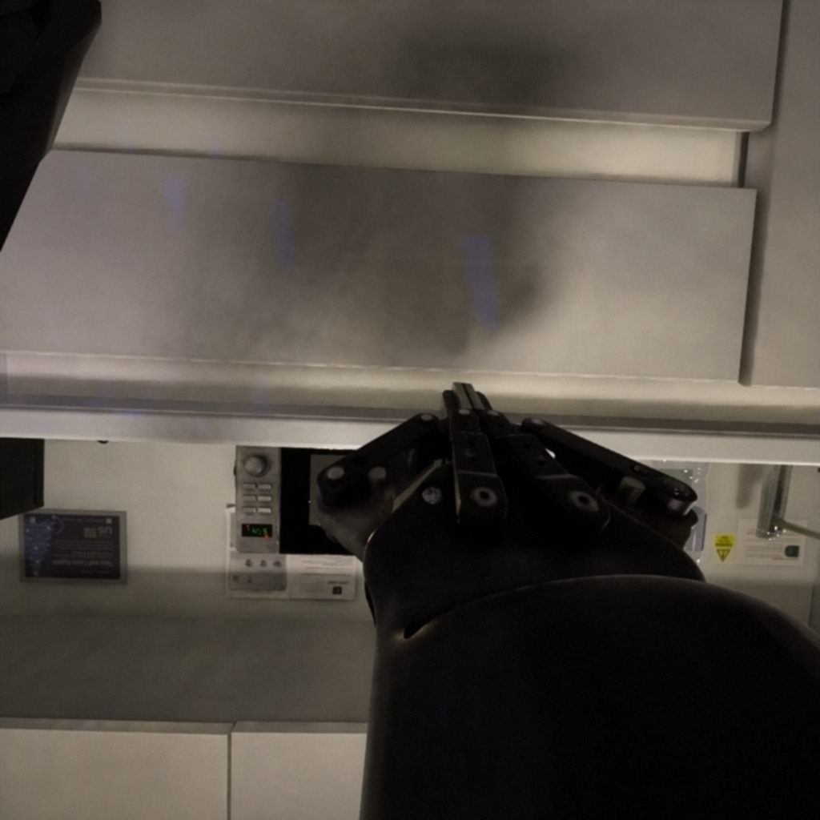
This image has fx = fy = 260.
In the wrist camera frame, the gripper points at the point at <431, 311> by going up.
The end effector points straight at the drawer @ <621, 261> after shifting 5.3 inches right and 3.0 inches up.
The separation between the fingertips and the point at <131, 56> measures 13.3 inches.
Ignoring sideways offset, the drawer @ <621, 261> is ahead of the fingertips along the tool axis by 3.4 inches.
Counting only the direction the gripper points, the point at <154, 0> is ahead of the jaw tips by 6.0 inches.
